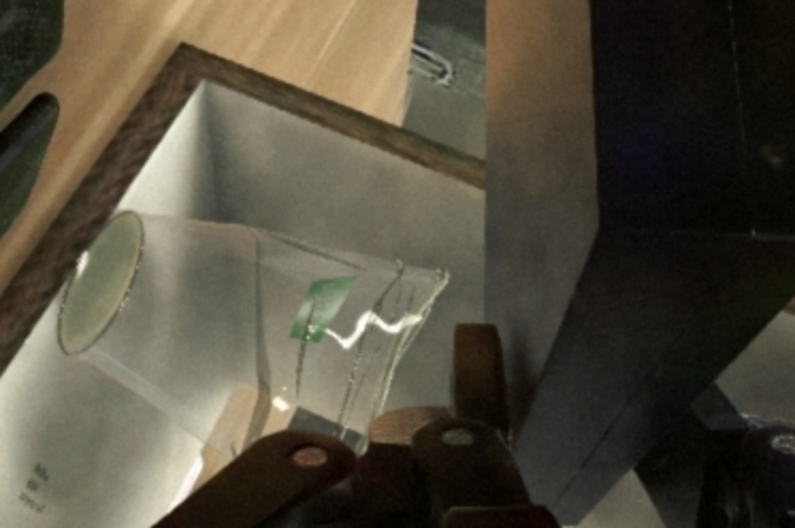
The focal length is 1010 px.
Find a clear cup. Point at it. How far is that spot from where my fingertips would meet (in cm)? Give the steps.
Where the fingertips would meet: pixel (560, 380), depth ~ 17.2 cm
Clear cup: pixel (342, 328), depth ~ 31.6 cm
Forward = object depth - fingertip depth = 31.6 - 17.2 = 14.4 cm
Right of the fingertips ~ -4.4 cm
Down from the fingertips ~ -0.1 cm
Total distance = sqrt(forward**2 + right**2 + down**2) = sqrt(14.4**2 + (-4.4)**2 + (-0.1)**2) = 15.1 cm
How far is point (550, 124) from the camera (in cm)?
11.9
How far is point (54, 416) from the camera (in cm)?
37.0
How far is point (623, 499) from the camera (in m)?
0.543
